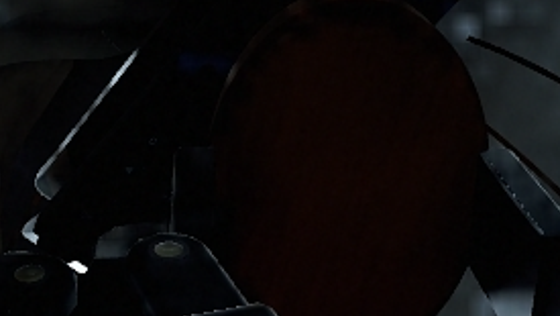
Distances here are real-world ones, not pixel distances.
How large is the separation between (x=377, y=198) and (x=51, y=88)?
5.17 inches

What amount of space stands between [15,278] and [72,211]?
121mm

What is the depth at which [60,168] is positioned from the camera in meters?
0.25

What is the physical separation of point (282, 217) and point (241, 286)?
16 mm

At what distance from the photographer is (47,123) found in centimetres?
27.8

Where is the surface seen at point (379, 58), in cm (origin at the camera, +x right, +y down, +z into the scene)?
(1.7, -1.7, 15.9)

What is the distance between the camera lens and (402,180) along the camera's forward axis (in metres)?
0.17

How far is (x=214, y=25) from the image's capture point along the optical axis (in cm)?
21.5

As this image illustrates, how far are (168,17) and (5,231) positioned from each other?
0.267 ft

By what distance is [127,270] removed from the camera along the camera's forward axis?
4.79 inches

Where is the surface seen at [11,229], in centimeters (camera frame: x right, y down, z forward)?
(-7.9, 2.1, 26.0)

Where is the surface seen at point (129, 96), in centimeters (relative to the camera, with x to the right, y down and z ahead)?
(-4.1, -1.6, 24.0)

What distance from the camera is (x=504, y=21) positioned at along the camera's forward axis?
277 mm

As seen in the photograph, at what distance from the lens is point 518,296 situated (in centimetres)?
14.7

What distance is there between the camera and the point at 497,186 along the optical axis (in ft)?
0.51

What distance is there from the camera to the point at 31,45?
0.776 ft
